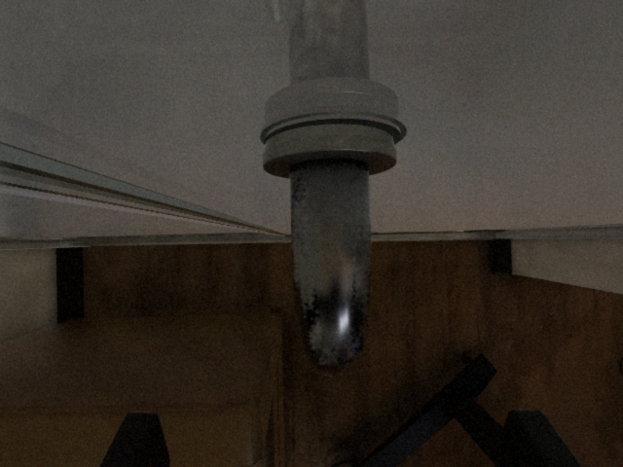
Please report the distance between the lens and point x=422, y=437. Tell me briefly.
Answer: Maybe 1098mm.
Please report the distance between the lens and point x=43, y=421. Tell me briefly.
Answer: Maybe 502mm.
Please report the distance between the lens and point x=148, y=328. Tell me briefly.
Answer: Maybe 947mm.
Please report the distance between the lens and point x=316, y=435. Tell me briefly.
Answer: Maybe 1234mm.
